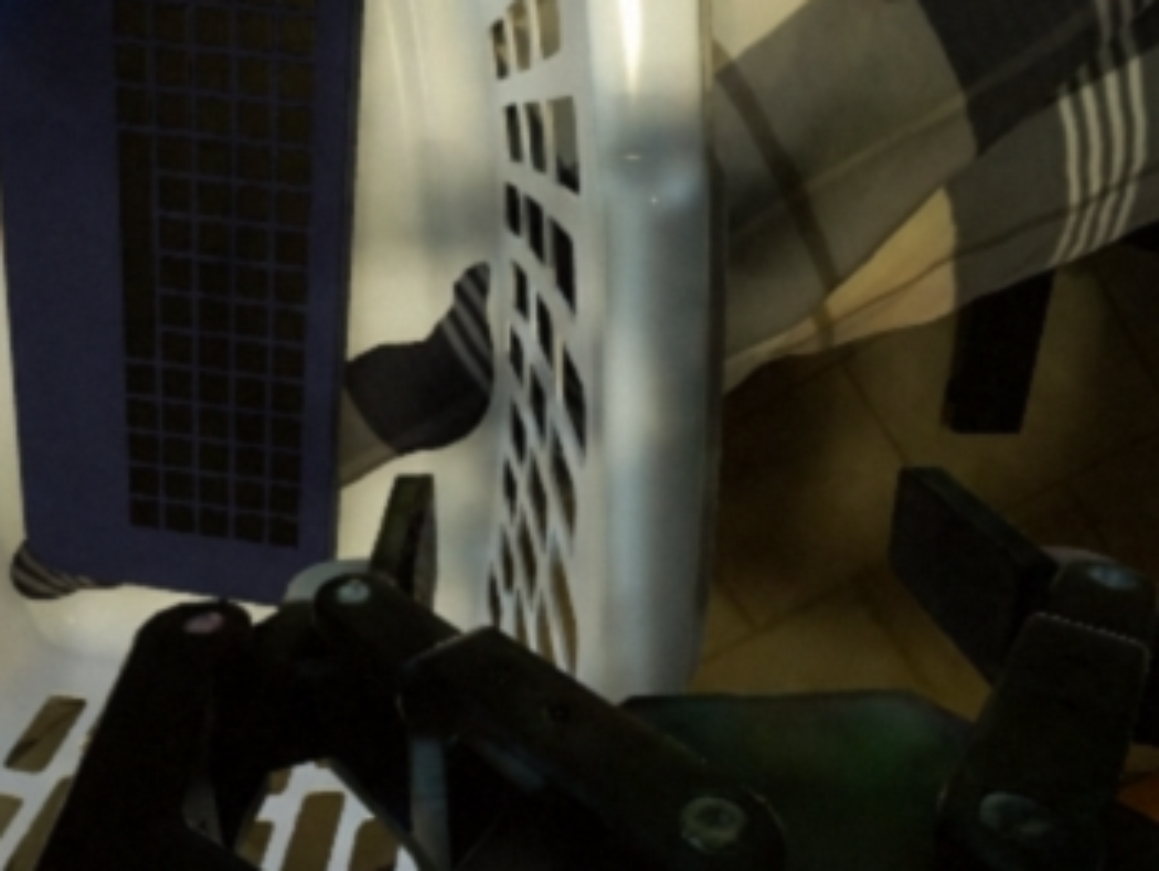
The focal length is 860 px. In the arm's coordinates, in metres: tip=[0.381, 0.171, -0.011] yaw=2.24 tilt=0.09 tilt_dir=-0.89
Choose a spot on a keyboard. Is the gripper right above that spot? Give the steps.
Keyboard: pixel (187, 48)
Where the gripper would land: (653, 477)
Gap right in the image ≈ -0.192 m
Gap up in the image ≈ 0.097 m
Image right, in the arm's axes = (cos(yaw), sin(yaw)) = (cos(2.24), sin(2.24)) = (-0.620, 0.784)
Image up, in the arm's axes = (-sin(yaw), cos(yaw)) = (-0.784, -0.620)
Move = gap right * image right + gap up * image up = -0.192 * (-0.620, 0.784) + 0.097 * (-0.784, -0.620) = (0.043, -0.211) m
Target = tip + move = (0.381, 0.171) + (0.043, -0.211) = (0.424, -0.040) m
Length of the move = sqrt(0.043^2 + (-0.211)^2) = 0.215 m
Lined up (within 0.02 m)? 0.215 >= 0.02, so no
